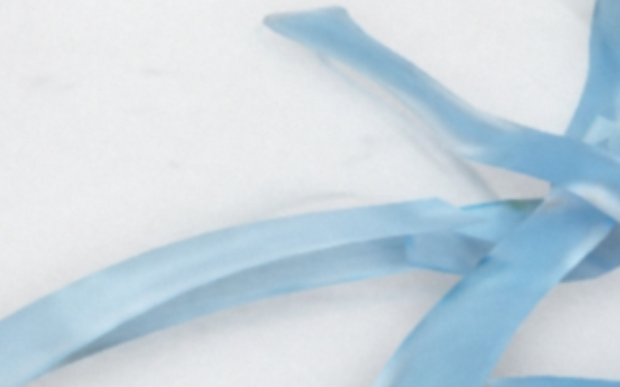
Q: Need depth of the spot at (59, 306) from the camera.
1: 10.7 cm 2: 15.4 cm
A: 1
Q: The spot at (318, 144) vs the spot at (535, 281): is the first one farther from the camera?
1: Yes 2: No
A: 1
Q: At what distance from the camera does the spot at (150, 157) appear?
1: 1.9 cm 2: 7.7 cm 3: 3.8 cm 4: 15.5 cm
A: 4
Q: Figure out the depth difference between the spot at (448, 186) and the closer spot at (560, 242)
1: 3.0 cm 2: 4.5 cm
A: 1
